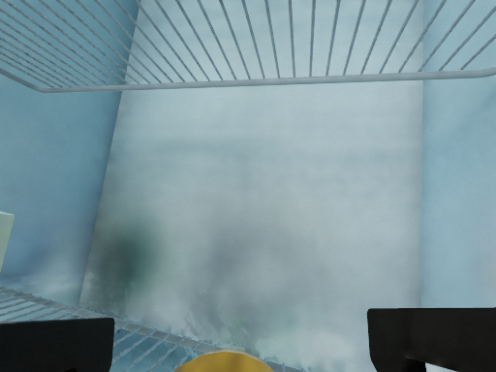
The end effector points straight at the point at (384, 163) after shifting 19.5 centimeters right and 11.0 centimeters up.
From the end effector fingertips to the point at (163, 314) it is 35.7 centimeters.
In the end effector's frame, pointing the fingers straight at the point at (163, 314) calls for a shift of 13.3 centimeters left and 12.0 centimeters down.
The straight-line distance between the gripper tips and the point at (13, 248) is 39.3 centimeters.
